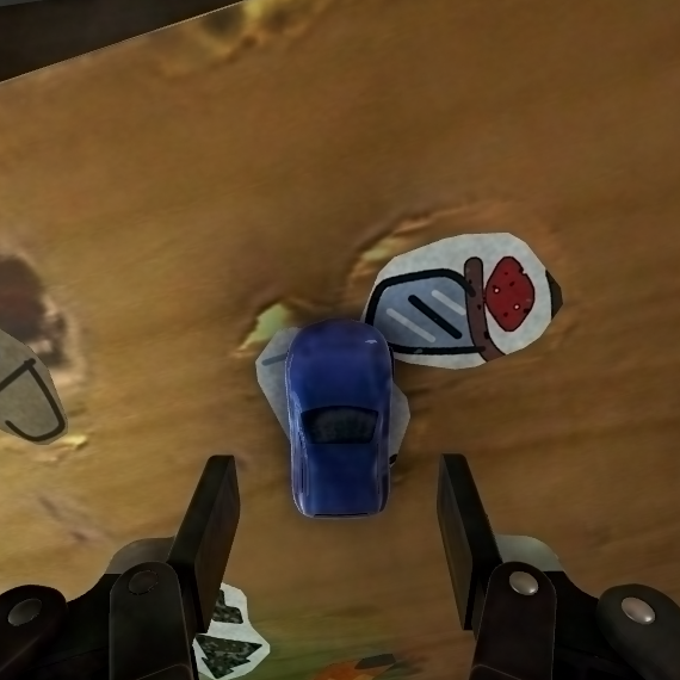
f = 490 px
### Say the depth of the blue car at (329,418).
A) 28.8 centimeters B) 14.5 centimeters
B

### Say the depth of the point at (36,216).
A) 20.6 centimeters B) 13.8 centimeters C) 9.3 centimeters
B

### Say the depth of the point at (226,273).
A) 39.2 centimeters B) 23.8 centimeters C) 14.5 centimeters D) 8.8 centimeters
C

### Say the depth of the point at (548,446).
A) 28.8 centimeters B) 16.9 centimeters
B

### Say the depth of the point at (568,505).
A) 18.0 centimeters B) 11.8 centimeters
A

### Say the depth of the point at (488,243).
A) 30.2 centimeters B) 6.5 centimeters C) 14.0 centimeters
C

